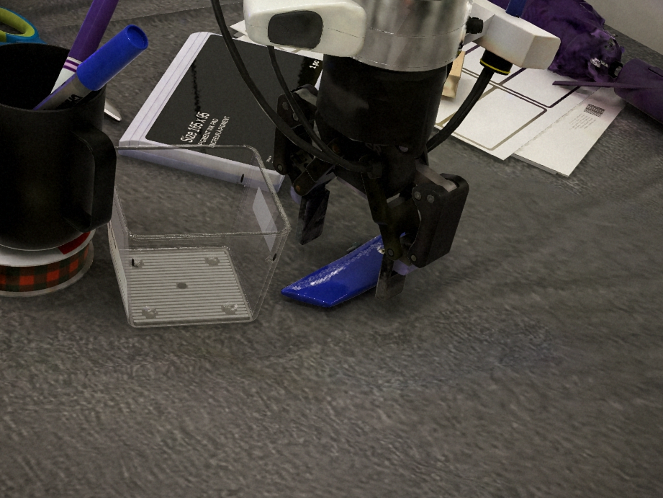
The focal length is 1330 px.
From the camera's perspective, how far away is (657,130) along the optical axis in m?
1.153

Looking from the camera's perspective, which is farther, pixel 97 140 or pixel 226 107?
pixel 226 107

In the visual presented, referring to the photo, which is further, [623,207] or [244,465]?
[623,207]

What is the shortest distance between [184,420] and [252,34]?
223 mm

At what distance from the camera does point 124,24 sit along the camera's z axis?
44.95 inches

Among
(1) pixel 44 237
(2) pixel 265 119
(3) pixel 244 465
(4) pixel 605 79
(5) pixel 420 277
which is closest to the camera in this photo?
(3) pixel 244 465

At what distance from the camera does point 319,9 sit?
2.423ft

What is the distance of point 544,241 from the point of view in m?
0.977

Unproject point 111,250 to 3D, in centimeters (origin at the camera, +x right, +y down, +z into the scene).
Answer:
(-14.1, 0.1, 85.4)

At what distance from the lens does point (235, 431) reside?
2.506 feet

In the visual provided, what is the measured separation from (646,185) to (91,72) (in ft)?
1.675

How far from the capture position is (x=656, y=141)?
113.5 centimetres

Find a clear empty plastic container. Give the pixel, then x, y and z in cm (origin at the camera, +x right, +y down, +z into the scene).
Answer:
(219, 251), at (-6.6, 0.1, 78.9)

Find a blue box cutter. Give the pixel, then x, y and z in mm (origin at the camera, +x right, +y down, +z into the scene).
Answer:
(345,286), at (9, 25, 874)

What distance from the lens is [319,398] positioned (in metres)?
0.798

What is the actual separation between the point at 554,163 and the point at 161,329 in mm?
393

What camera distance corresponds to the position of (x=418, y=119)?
2.591ft

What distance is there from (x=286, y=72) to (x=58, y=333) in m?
0.364

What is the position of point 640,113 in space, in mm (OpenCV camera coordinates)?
(272, -119, 1173)
